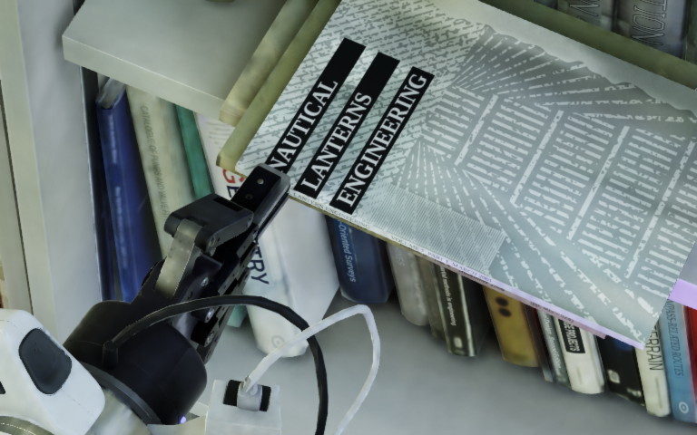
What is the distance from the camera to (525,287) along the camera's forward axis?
1191 millimetres

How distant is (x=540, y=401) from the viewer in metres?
1.67

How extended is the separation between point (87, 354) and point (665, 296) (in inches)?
12.42

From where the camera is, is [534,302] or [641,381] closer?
[534,302]

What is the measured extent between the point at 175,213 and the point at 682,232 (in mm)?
286

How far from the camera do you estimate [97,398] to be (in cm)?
108.5

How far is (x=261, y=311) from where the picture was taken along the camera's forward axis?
1625 mm

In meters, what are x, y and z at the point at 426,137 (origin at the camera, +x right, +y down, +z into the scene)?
(0.044, -0.045, 1.243)

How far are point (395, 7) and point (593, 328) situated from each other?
9.23 inches

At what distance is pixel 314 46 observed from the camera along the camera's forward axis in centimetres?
127.4

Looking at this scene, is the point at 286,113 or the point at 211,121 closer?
the point at 286,113

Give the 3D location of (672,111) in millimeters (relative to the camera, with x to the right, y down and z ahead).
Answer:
(186, -61, 1264)

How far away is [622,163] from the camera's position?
4.072 feet

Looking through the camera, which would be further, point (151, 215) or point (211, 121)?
point (151, 215)

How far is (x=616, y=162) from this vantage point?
1.24 metres

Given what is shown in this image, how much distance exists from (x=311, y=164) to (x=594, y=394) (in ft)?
1.70

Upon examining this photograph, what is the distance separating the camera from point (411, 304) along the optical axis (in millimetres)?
1672
